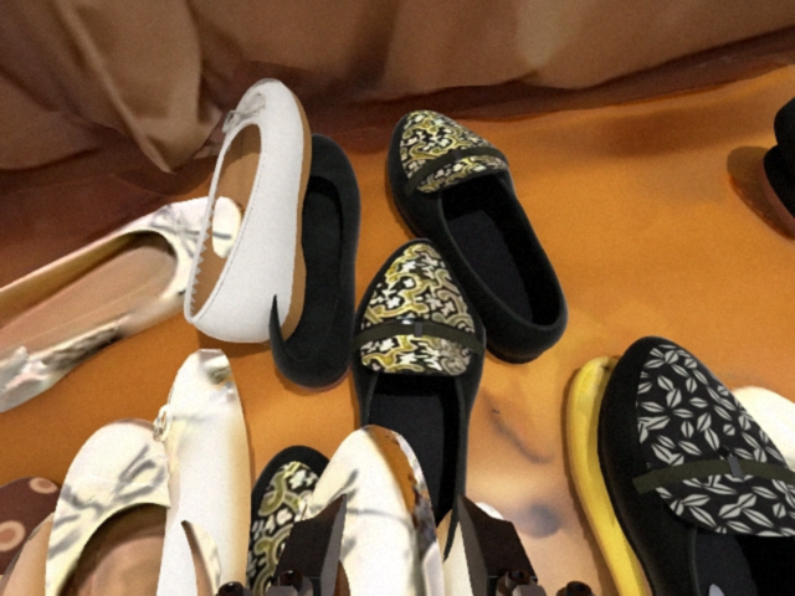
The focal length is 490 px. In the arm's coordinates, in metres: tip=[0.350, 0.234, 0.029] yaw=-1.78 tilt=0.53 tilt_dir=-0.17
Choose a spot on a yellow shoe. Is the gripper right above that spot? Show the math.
Yellow shoe: at (583, 389)
Where the gripper would land: (403, 506)
Gap right in the image ≈ 0.113 m
Gap up in the image ≈ 0.073 m
Image right, in the arm's axes = (cos(yaw), sin(yaw)) = (cos(-1.78), sin(-1.78)) = (-0.208, -0.978)
Image up, in the arm's axes = (-sin(yaw), cos(yaw)) = (0.978, -0.208)
Move = gap right × image right + gap up × image up = 0.113 × (-0.208, -0.978) + 0.073 × (0.978, -0.208) = (0.048, -0.126) m
New position = tip + move = (0.350, 0.234) + (0.048, -0.126) = (0.398, 0.108) m
Length of the move = √(0.048² + (-0.126)²) = 0.135 m
Lined up (within 0.02 m)? 0.135 ≥ 0.02, so no
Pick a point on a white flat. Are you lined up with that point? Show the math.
White flat: at (222, 312)
Where the gripper would land: (403, 506)
Gap right in the image ≈ -0.108 m
Gap up in the image ≈ 0.109 m
Image right, in the arm's axes = (cos(yaw), sin(yaw)) = (cos(-1.78), sin(-1.78)) = (-0.208, -0.978)
Image up, in the arm's axes = (-sin(yaw), cos(yaw)) = (0.978, -0.208)
Move = gap right × image right + gap up × image up = -0.108 × (-0.208, -0.978) + 0.109 × (0.978, -0.208) = (0.129, 0.083) m
New position = tip + move = (0.350, 0.234) + (0.129, 0.083) = (0.479, 0.317) m
Length of the move = √(0.129² + 0.083²) = 0.153 m
Lined up (within 0.02 m)? 0.153 ≥ 0.02, so no
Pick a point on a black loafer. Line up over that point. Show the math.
Black loafer: at (466, 207)
Where the gripper would land: (403, 506)
Gap right in the image ≈ 0.050 m
Gap up in the image ≈ 0.224 m
Image right, in the arm's axes = (cos(yaw), sin(yaw)) = (cos(-1.78), sin(-1.78)) = (-0.208, -0.978)
Image up, in the arm's axes = (-sin(yaw), cos(yaw)) = (0.978, -0.208)
Move = gap right × image right + gap up × image up = 0.050 × (-0.208, -0.978) + 0.224 × (0.978, -0.208) = (0.209, -0.095) m
New position = tip + move = (0.350, 0.234) + (0.209, -0.095) = (0.559, 0.139) m
Length of the move = √(0.209² + (-0.095)²) = 0.230 m
Lined up already (within 0.02 m)? 0.230 ≥ 0.02, so no
